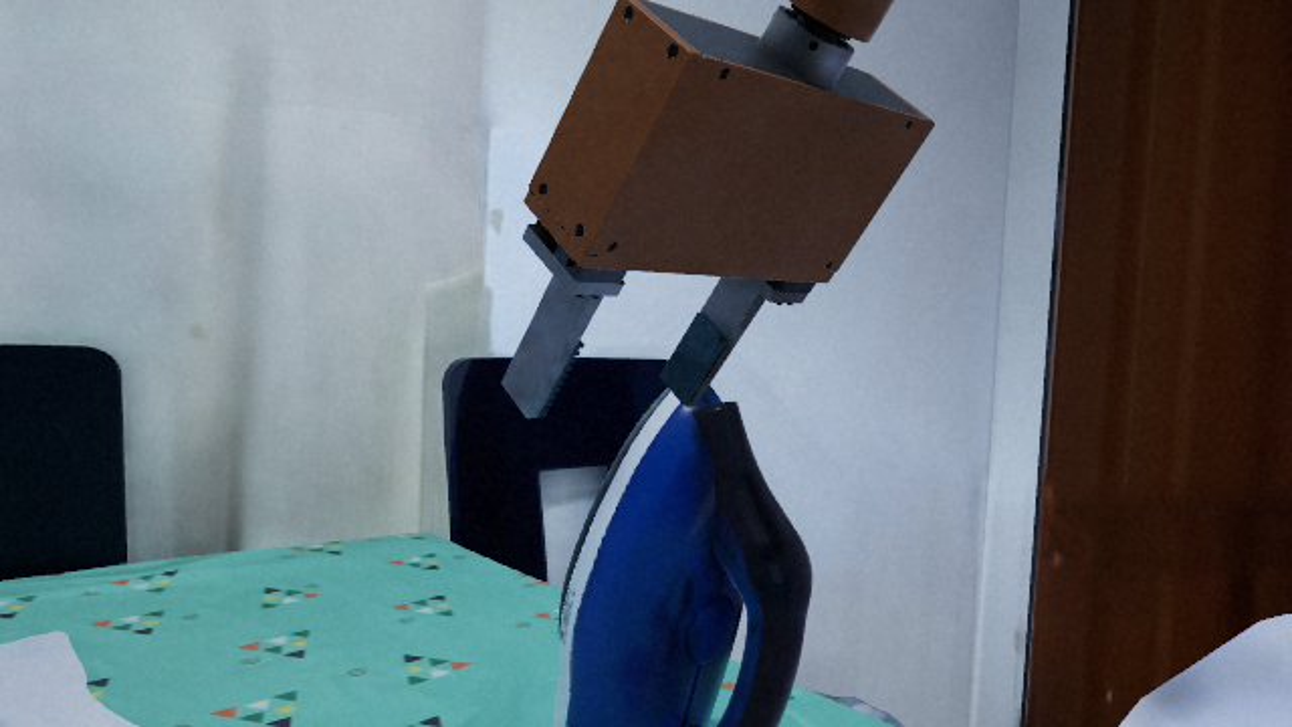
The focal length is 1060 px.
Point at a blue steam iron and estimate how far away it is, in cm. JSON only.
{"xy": [723, 540], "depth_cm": 57.9}
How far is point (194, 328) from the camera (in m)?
1.16
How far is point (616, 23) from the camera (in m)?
0.37
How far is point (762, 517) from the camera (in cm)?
57.4
